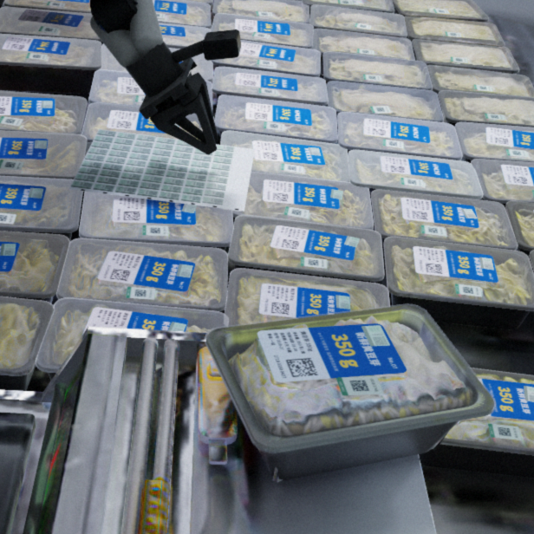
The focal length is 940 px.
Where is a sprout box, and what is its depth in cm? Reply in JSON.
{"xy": [479, 81], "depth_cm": 161.9}
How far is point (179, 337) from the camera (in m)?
0.79
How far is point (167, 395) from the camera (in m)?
0.73
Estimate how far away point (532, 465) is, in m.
0.92
